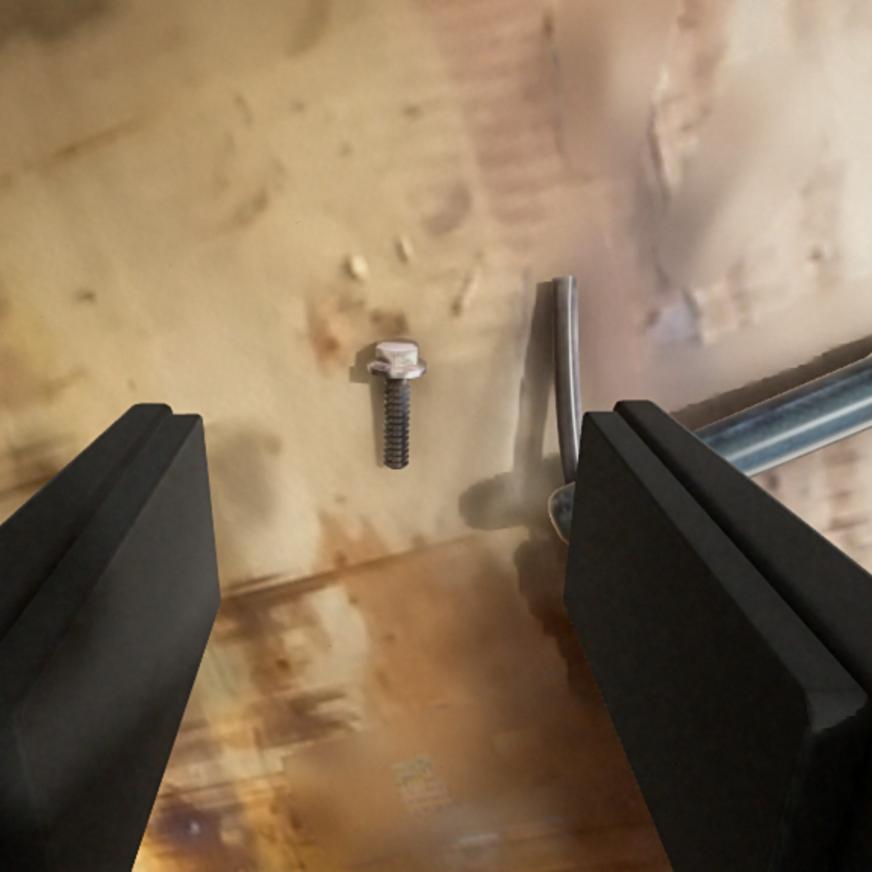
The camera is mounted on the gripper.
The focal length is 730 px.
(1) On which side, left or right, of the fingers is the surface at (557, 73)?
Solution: right
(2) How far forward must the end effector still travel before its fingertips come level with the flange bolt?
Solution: 7.7 centimetres
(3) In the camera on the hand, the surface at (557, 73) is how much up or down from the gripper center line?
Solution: up: 4.7 centimetres
